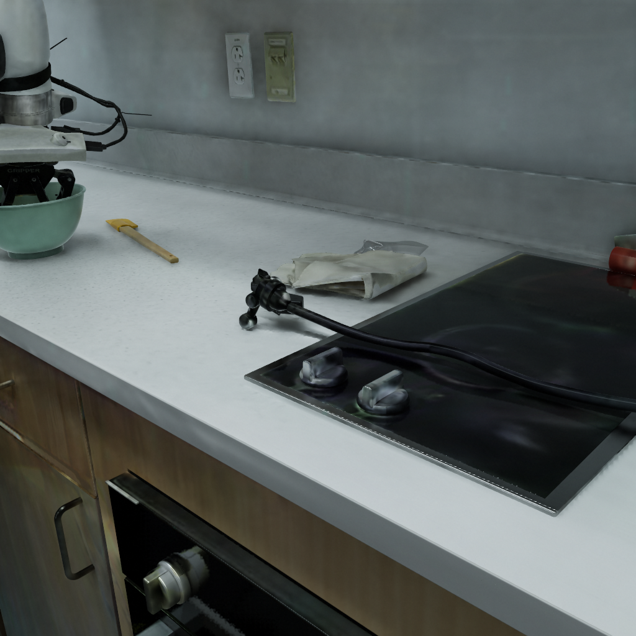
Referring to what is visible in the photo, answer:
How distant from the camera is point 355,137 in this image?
1224mm

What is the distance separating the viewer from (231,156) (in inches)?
56.44

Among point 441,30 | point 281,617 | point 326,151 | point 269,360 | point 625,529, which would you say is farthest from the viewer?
point 326,151

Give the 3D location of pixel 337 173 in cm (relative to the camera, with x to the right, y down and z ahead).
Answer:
(3.4, -24.8, 125.3)

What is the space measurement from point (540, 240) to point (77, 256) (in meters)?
0.66

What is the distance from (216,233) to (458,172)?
0.39m

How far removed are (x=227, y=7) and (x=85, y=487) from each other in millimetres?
916

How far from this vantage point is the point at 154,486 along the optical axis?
743mm

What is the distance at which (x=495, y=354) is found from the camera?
0.69 meters

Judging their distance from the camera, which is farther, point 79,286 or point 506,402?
point 79,286

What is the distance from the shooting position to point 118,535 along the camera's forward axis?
2.563 feet

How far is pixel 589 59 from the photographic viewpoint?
3.024 feet

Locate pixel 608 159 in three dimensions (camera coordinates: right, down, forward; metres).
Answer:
(0.375, -0.205, 0.941)

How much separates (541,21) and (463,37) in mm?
121

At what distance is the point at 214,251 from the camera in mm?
1062

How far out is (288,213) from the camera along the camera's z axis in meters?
1.26

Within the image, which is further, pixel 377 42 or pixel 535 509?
pixel 377 42
